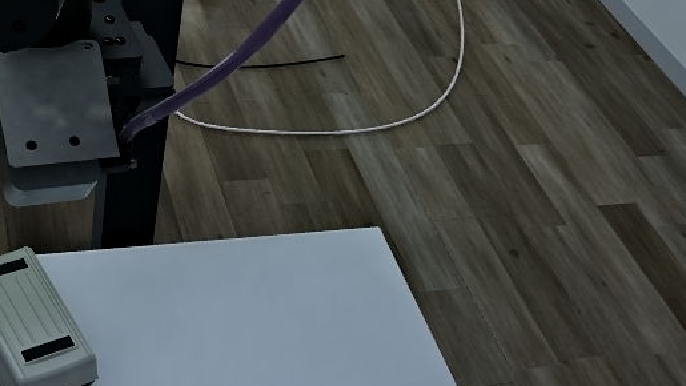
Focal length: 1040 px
Input: Is it the case that the surface at (120,157) lies farther from the camera than the whiteboard eraser at (29,376)? Write 1 for yes and 0 for no.
Output: 0
Input: Say whether the surface at (15,132) is located less than 0.35 m from the camera that shot this. Write 1 for yes and 0 for no.
Output: 0
Input: please estimate depth for the surface at (638,184)
(in m)
Output: 2.31
Input: how about the surface at (625,205), is it farther than 4 m from the camera
Write 1 for yes and 0 for no.
Output: 0
Input: The surface at (53,226) or the surface at (261,105): which one is farther away from the camera?
Output: surface at (261,105)
Input: Estimate the distance between the camera and the surface at (482,177). (in m)
Output: 2.21
Input: Now find how far the surface at (53,226) is from the whiteboard eraser at (29,376). (in m)
Output: 1.27
Input: Distance from the surface at (482,177) to the surface at (625,205) (m)?
Output: 0.32
